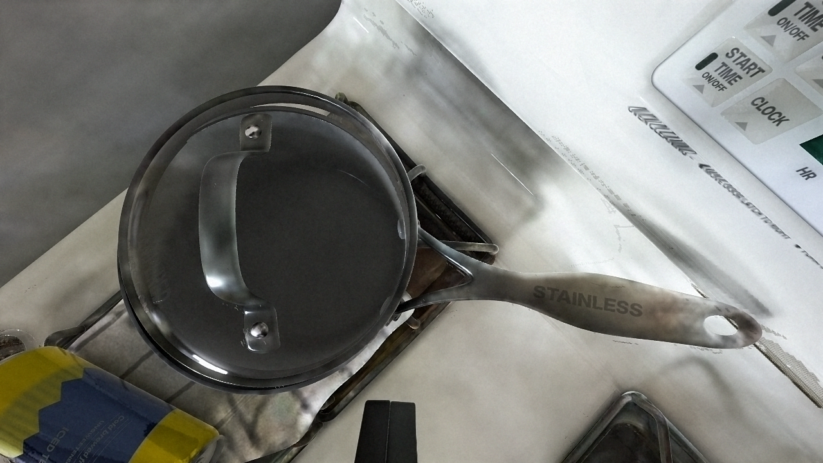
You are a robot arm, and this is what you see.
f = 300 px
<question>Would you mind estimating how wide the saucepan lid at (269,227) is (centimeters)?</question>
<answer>16.6</answer>
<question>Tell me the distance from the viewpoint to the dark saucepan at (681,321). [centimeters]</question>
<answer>13.8</answer>
